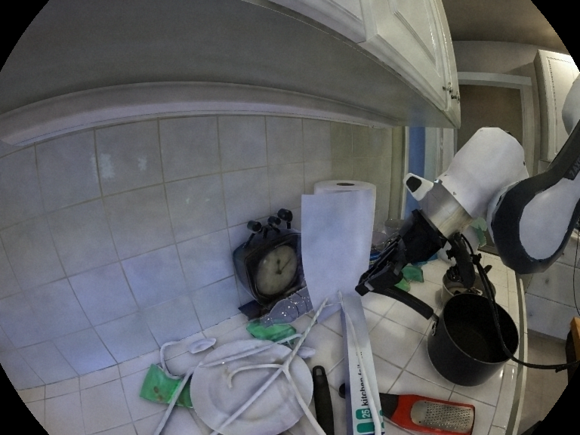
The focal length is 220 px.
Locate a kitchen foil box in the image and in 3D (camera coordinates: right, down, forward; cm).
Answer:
(359, 397), at (9.5, 24.9, 22.8)

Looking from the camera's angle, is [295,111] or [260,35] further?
[295,111]

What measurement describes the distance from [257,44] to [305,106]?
8.86 inches

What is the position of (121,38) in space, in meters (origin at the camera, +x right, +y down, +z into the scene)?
(-0.119, -0.127, 0.088)

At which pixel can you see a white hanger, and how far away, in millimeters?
[158,430], 184 millimeters

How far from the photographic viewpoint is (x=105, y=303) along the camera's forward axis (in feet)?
0.939

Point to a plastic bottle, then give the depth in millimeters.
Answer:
(301, 306), 468 millimeters

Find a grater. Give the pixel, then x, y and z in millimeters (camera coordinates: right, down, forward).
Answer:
(439, 414), at (232, 307, 192)

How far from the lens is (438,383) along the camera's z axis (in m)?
0.260

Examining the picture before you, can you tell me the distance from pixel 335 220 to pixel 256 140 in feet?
0.769

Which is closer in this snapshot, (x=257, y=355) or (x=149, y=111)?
(x=149, y=111)

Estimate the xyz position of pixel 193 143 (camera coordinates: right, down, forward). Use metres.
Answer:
(-0.170, -0.130, 0.355)

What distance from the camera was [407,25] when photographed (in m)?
0.195

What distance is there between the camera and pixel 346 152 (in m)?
0.651

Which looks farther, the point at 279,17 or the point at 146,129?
the point at 146,129

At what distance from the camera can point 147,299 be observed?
0.346m

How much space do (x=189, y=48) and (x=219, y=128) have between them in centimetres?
24.5

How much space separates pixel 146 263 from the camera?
0.338 meters

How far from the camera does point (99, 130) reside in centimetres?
23.8

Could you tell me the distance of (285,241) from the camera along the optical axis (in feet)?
1.522

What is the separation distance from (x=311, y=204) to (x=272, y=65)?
28.6 centimetres
